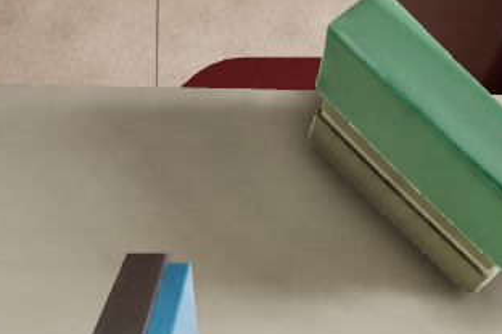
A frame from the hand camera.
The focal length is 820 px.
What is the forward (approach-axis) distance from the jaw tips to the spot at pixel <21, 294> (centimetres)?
6.8 cm
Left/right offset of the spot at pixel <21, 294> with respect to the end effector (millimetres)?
left 82 mm
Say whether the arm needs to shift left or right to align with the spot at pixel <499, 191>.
right
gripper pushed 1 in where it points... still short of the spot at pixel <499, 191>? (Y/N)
Y
